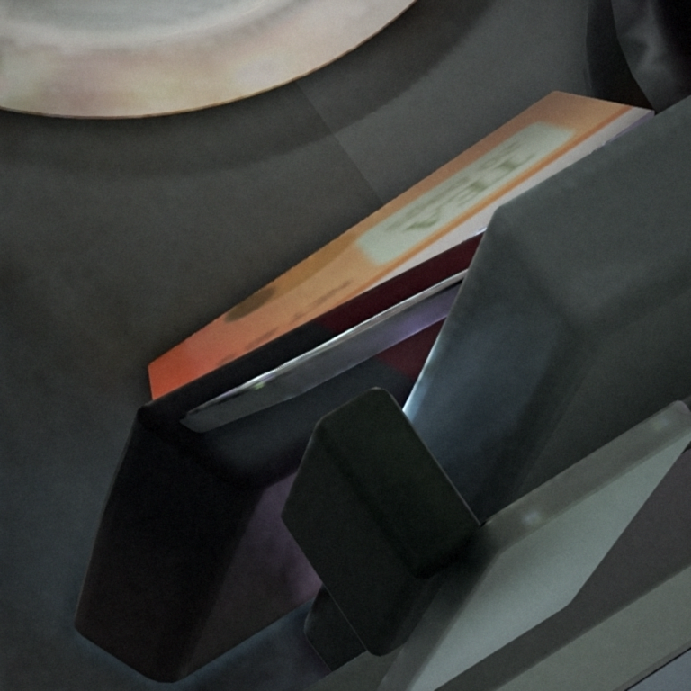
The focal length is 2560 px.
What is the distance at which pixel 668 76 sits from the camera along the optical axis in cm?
64.5

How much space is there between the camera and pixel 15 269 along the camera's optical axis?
2.147 feet

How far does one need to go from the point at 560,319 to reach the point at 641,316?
14 millimetres

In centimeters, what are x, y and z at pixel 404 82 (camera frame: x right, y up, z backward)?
(1.6, 7.0, -68.4)

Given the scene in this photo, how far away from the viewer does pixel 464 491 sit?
502 mm

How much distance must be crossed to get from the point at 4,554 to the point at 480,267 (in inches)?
8.50

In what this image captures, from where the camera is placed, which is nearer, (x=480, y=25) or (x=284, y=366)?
(x=284, y=366)

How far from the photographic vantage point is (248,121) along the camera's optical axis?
67.6cm

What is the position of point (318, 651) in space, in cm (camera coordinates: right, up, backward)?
(-0.6, -7.4, -61.6)

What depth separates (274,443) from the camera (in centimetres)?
51.5

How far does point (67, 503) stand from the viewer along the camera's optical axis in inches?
24.86

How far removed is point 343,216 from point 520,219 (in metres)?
0.23

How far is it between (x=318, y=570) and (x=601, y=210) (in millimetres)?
86

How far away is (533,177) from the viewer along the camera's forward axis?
0.58 metres

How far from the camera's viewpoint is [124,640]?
1.972ft

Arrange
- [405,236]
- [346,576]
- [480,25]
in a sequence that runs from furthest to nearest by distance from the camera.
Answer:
[480,25] → [405,236] → [346,576]

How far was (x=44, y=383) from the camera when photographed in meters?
0.64

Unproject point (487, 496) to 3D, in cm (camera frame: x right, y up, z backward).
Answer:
(2.7, -2.9, -49.5)

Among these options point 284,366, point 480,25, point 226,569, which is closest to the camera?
point 284,366

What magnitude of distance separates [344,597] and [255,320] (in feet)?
0.56

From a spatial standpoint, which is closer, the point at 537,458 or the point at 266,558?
the point at 537,458

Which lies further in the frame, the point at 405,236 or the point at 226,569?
the point at 405,236

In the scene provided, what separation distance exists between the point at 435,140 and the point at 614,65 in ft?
0.17
